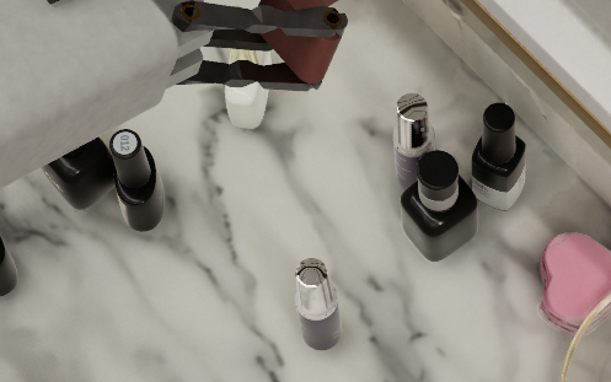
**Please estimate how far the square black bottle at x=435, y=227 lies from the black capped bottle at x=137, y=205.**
Approx. 0.14m

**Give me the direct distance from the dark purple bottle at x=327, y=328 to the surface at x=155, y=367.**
Approx. 0.09m

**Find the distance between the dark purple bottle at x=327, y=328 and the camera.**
Approx. 1.37m

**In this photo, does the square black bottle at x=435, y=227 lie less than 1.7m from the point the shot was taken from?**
Yes

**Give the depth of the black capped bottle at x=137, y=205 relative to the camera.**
Approx. 1.40m

